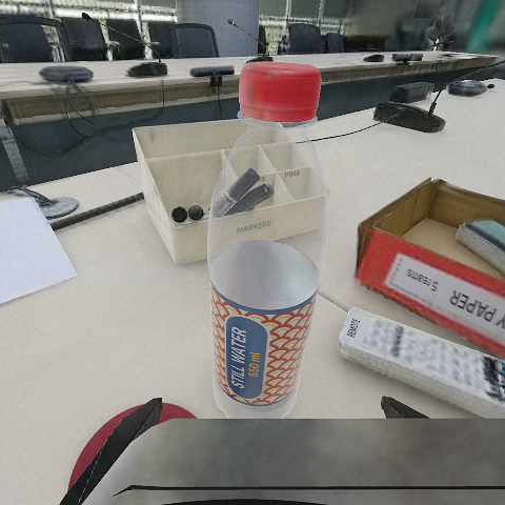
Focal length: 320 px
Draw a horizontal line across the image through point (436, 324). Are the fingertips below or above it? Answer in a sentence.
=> The fingertips appear below point (436, 324) in the image.
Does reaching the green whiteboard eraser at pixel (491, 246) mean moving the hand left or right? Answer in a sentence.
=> Aligning the TCP with the green whiteboard eraser at pixel (491, 246) requires a shift to the right.
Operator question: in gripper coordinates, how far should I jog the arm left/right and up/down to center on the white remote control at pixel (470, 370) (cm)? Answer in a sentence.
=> The in-plane displacement from the gripper axis to the white remote control at pixel (470, 370) amounts to 16.5 cm to the right and 8.1 cm down.
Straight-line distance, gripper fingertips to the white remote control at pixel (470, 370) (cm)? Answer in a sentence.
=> The distance separating the white remote control at pixel (470, 370) from the fingertips is 21.2 cm.
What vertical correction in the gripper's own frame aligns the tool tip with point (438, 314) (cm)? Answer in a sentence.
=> The up/down move of the end effector in its own frame that lines it up with point (438, 314) is 7.3 cm down.
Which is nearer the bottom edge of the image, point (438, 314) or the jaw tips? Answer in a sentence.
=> The jaw tips are nearer the bottom of the image than point (438, 314).
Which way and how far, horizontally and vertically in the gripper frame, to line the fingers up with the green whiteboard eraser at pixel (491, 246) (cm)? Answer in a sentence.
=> The sideways and vertical offset from the gripper's axis to the green whiteboard eraser at pixel (491, 246) is 29.1 cm to the right and 3.6 cm down.
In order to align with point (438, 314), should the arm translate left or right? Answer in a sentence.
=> To grasp point (438, 314), the jaws have to slide right.
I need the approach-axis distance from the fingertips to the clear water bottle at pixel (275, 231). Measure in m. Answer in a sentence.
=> The approach depth from the fingertips to the clear water bottle at pixel (275, 231) is about 0.033 m.
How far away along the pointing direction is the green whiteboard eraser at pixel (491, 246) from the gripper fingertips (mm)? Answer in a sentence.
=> Depth-wise, along the approach, the green whiteboard eraser at pixel (491, 246) lies in front of the fingers by 273 mm.
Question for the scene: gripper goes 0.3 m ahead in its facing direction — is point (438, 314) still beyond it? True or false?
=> False
